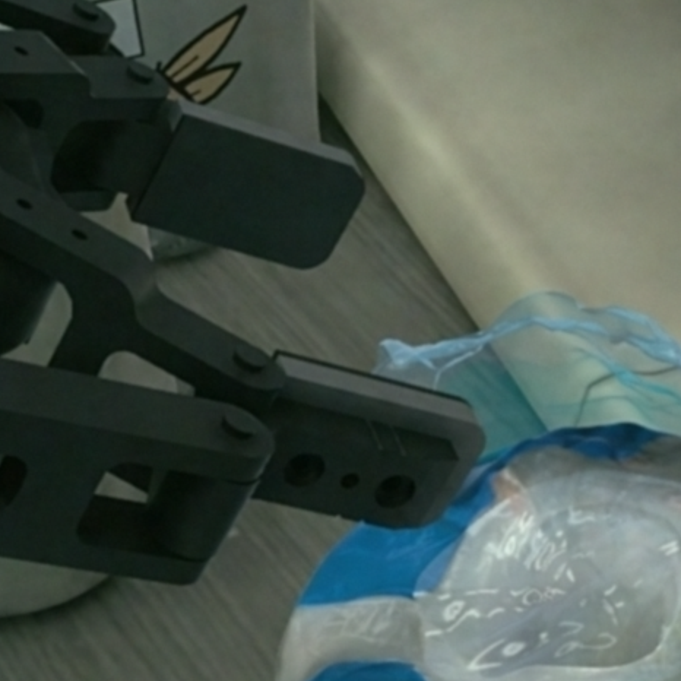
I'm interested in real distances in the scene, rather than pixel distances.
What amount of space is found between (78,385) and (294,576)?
28.6cm

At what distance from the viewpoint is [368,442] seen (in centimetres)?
38.5

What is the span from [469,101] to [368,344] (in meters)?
0.09

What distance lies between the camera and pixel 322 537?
640 millimetres

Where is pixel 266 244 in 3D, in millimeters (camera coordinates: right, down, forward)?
(-13, -17, 458)

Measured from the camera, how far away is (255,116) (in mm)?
722

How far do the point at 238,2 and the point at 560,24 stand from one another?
0.11 metres

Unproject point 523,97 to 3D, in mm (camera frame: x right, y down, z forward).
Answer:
(52, -69, 739)

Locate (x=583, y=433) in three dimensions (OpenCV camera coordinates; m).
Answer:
(0.045, 0.017, 0.479)

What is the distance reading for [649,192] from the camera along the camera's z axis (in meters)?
0.70

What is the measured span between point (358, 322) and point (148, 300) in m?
0.33

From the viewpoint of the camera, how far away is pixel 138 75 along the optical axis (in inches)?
17.21

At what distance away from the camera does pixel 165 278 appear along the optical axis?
0.73 metres

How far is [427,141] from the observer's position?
2.355 feet

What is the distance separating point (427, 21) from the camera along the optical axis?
775mm

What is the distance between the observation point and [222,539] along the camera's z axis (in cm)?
36.6

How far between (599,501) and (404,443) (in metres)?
0.08

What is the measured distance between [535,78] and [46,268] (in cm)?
39.4
